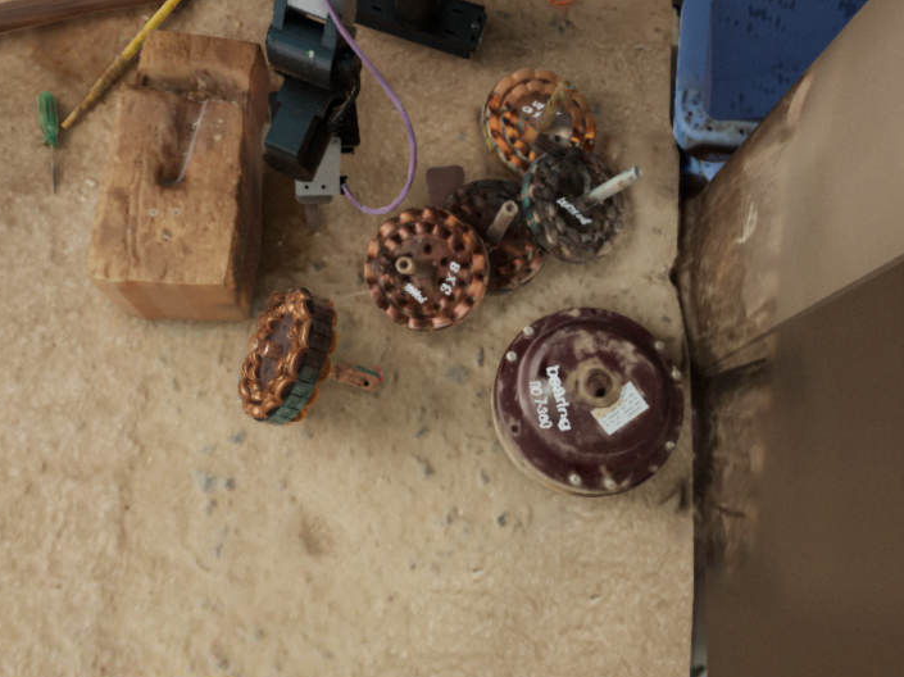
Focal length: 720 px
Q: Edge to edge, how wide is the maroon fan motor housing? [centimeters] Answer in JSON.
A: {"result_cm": 24.9}
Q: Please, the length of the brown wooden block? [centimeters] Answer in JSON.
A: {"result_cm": 37.2}
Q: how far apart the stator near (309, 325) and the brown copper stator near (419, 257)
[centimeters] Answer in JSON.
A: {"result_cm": 19.8}
